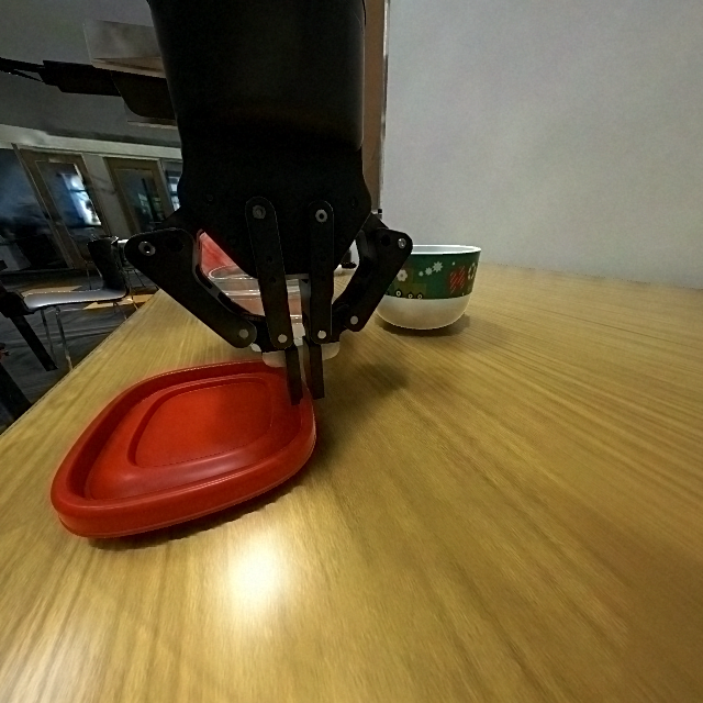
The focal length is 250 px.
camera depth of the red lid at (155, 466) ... 110 millimetres
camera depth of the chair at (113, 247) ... 1466 millimetres
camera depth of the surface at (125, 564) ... 95 millimetres
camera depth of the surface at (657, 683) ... 68 millimetres
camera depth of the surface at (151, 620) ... 81 millimetres
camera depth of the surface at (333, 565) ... 93 millimetres
